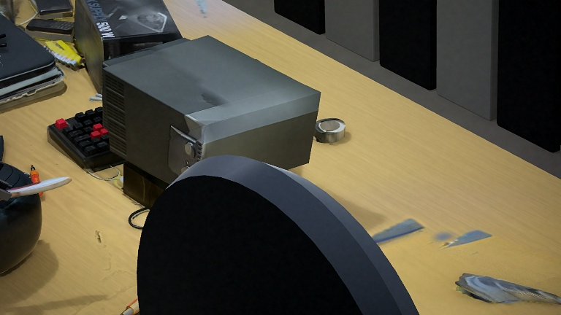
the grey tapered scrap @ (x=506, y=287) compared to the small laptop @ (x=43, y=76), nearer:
grey tapered scrap
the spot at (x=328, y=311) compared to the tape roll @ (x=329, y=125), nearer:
spot at (x=328, y=311)
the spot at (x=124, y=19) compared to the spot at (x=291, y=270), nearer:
spot at (x=291, y=270)
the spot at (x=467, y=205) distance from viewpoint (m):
3.60
